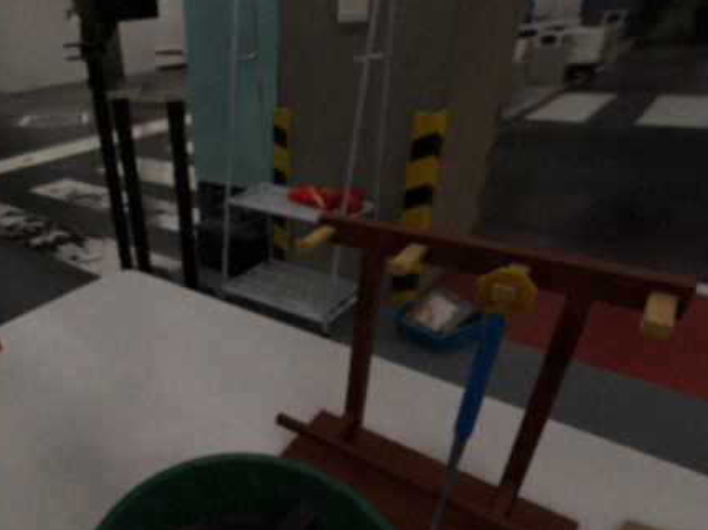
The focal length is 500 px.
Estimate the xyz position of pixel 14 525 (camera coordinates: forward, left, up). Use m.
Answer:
(0.318, 0.276, -0.218)

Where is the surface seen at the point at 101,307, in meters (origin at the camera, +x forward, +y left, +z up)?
(0.638, 0.367, -0.070)

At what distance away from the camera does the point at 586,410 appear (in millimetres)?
1862

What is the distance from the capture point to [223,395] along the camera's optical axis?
50.5 centimetres

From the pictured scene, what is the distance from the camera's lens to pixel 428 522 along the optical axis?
0.39 metres

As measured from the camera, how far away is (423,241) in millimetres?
347

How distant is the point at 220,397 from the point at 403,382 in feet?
0.64

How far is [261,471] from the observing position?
0.994ft

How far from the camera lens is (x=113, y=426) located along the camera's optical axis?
0.44 metres

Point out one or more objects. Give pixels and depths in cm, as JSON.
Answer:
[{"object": "rack", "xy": [332, 284], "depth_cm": 198.5}]

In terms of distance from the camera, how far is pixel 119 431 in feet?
1.42

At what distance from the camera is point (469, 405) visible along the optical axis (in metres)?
0.33
